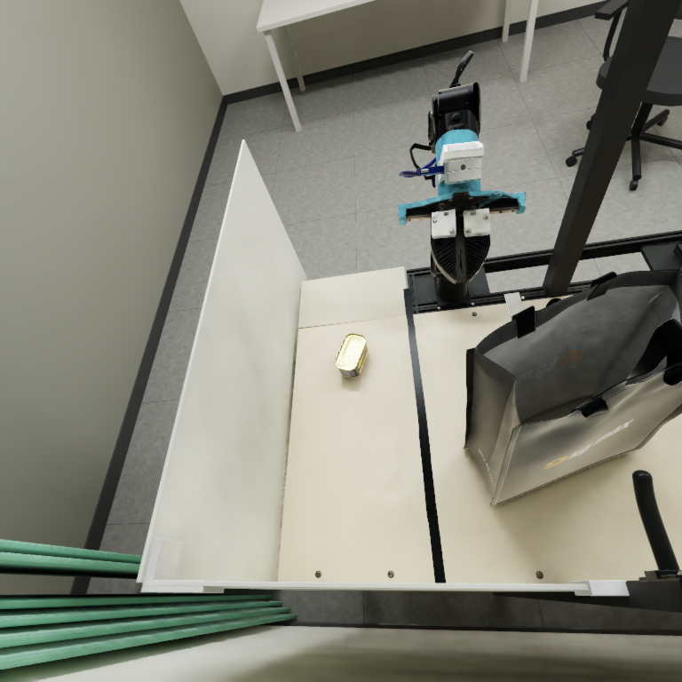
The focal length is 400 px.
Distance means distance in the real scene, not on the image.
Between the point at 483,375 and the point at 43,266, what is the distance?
1.884 meters

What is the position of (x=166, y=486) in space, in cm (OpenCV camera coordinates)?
(-21.9, 18.2, 50.4)

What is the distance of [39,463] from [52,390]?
0.293m

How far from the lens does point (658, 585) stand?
29.6cm

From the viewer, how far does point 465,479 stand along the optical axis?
801 millimetres

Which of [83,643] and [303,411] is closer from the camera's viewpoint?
[83,643]

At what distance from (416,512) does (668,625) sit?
1.130 m

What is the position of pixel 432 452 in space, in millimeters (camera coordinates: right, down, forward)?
(193, 234, 843)

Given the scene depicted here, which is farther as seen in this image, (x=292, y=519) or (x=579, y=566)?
(x=292, y=519)

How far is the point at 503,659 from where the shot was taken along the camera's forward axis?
74.5cm

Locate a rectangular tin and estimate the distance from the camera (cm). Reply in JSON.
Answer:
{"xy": [352, 359], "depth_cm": 94.9}

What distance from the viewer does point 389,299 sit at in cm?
107.6

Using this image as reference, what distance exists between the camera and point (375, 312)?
1065 mm

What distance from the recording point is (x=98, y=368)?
1911 mm

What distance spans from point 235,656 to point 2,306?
149.1cm

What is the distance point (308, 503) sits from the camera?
84.5 centimetres

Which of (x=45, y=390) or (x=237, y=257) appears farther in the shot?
(x=45, y=390)

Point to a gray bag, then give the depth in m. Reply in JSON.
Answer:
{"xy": [562, 358], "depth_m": 0.678}

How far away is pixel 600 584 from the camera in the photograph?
1.159ft
